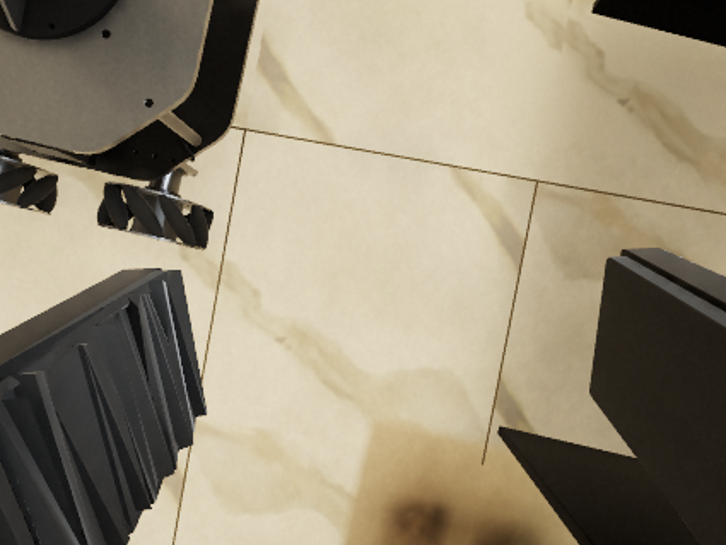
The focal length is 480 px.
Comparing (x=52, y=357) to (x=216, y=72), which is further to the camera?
(x=216, y=72)

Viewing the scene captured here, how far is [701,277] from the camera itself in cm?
6.3

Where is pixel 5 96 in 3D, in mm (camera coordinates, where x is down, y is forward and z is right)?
(-235, 743, -488)

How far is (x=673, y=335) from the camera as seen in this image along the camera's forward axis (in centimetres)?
5.9

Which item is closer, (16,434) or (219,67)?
(16,434)

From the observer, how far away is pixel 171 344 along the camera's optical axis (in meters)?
0.08

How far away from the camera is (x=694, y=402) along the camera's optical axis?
5.4 centimetres

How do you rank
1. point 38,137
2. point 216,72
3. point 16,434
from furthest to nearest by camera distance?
1. point 216,72
2. point 38,137
3. point 16,434

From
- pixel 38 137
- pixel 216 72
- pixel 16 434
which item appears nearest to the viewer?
pixel 16 434

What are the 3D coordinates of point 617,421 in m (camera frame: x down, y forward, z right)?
(0.025, 0.074, 0.042)

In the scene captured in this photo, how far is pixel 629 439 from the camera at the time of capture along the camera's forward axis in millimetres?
70

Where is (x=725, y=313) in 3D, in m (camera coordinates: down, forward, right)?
(0.005, 0.053, 0.043)

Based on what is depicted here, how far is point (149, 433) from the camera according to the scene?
0.07 metres

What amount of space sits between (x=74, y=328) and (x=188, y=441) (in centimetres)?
3.2

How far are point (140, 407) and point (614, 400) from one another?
0.07m

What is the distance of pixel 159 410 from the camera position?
2.89 inches

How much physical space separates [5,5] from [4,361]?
33.66 inches

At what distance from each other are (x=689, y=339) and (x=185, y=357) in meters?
0.08

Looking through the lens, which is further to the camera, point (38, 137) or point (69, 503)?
point (38, 137)

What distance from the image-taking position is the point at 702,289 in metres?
0.06

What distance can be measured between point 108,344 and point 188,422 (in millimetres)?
25

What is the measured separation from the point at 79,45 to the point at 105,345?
82.7cm

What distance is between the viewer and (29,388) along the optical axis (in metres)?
0.05
